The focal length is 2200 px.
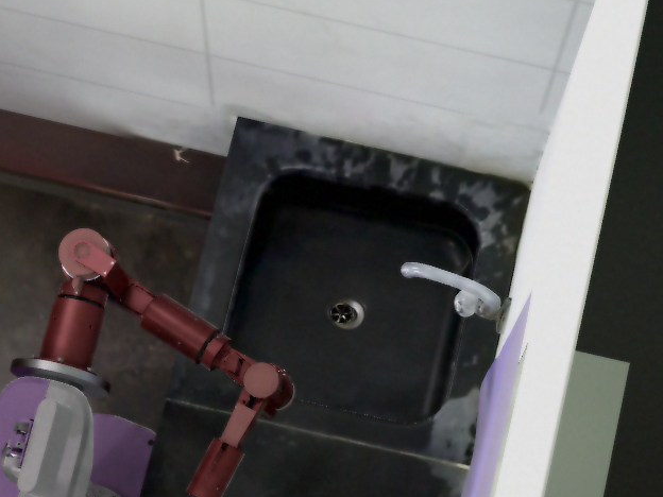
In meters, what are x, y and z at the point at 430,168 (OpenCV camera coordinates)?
(0.193, -0.156, 4.292)

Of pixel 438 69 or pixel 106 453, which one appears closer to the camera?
pixel 438 69

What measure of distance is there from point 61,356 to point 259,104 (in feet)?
2.343

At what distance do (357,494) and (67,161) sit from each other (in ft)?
3.914

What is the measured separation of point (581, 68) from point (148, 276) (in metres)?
1.934

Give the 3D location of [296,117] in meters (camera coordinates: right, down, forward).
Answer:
(-0.066, -0.252, 4.239)

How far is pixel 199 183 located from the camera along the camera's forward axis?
4.807 m

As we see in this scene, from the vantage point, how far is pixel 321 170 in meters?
4.287

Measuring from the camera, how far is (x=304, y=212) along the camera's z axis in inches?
175.57

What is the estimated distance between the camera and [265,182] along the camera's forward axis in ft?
14.048

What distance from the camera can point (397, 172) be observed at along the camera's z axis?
14.070 feet

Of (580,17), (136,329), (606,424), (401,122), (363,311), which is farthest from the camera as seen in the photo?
(136,329)

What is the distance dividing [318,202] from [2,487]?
3.489ft

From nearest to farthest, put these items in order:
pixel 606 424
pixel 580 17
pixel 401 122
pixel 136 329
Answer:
pixel 606 424, pixel 580 17, pixel 401 122, pixel 136 329

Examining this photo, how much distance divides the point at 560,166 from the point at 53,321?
3.249ft

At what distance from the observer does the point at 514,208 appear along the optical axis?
427.2 centimetres

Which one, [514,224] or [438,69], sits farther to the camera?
[514,224]

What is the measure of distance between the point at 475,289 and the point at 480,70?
16.05 inches

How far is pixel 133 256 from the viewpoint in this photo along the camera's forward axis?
5089mm

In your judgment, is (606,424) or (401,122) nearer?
(606,424)

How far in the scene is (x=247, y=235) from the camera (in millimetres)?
4252

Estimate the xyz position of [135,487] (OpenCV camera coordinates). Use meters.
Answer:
(-0.411, 0.503, 4.629)

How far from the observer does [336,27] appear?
3.747 metres
